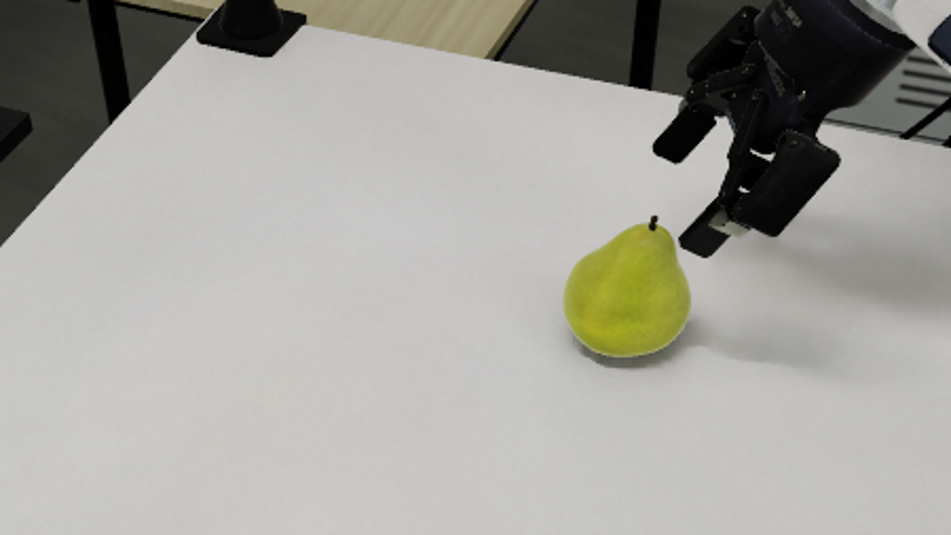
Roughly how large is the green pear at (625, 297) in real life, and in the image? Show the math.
Actual size ≈ 7.8 cm
Opposite edges: (568, 326), (682, 269)
Size in pixels = √((682 − 568)² + (326 − 269)²) = 127 px
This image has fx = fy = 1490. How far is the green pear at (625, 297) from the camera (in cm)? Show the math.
Distance from the camera = focal length × actual size ÷ size in pixels = 1490 × 7.8 ÷ 127 = 91.5 cm
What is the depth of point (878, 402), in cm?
90.9
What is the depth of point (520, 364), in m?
0.95
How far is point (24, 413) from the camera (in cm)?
95.5
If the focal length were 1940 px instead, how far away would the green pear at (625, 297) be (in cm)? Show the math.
Distance from the camera = focal length × actual size ÷ size in pixels = 1940 × 7.8 ÷ 127 = 119.1 cm
